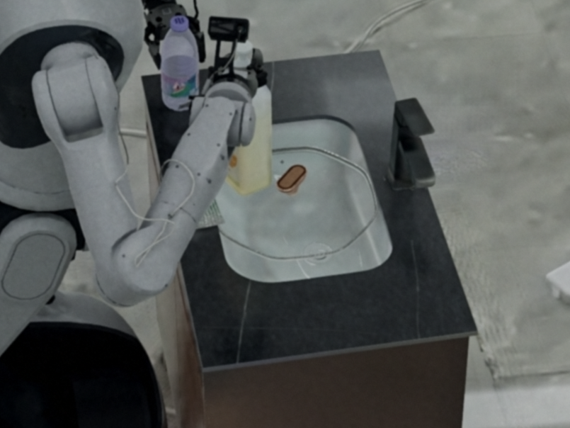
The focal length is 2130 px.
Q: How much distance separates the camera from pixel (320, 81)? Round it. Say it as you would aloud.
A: Four hundred nineteen centimetres.
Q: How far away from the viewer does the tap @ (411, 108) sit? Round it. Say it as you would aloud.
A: Three hundred eighty-four centimetres.
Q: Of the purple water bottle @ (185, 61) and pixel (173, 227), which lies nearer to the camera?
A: Pixel (173, 227).
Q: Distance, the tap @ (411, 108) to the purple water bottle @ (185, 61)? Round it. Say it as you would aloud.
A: Forty-five centimetres.
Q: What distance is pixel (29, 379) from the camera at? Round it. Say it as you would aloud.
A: Four hundred thirty-three centimetres.
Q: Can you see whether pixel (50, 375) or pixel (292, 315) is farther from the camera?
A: Pixel (50, 375).
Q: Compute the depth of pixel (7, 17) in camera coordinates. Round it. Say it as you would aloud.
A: Three hundred forty-two centimetres.
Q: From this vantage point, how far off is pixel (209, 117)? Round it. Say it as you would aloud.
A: Three hundred forty-six centimetres.
